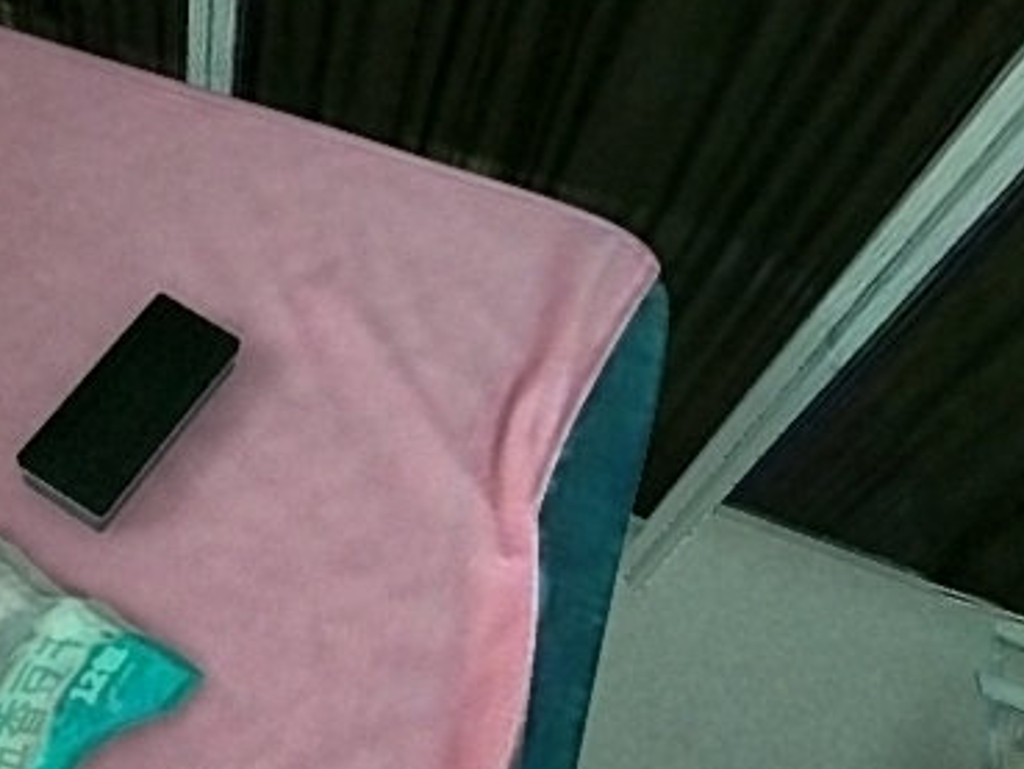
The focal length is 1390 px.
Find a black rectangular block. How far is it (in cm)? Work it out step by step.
Position in the image: (131, 428)
Edge pixels: (53, 502), (203, 316)
Size in the image = √((203 − 53)² + (502 − 316)²) = 239 px
Physical size ≈ 11.4 cm
Depth = focal length × physical size ÷ size in the image = 1390 × 11.4 ÷ 239 = 66.3 cm
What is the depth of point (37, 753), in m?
0.581
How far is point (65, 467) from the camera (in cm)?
63.2
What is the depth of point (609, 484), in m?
0.706
